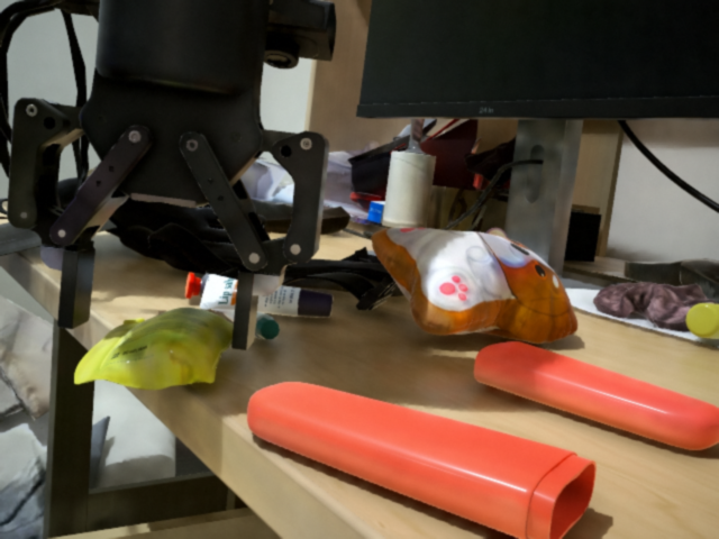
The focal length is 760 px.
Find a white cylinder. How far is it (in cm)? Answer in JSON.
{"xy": [418, 165], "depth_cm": 110.0}
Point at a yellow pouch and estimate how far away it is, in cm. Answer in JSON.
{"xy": [201, 341], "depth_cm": 33.1}
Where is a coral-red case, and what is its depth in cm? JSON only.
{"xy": [372, 434], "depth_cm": 23.7}
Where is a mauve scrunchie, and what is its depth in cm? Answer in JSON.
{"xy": [667, 300], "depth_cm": 59.6}
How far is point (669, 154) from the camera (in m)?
1.04
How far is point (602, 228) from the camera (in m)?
1.11
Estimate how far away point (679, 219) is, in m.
1.02
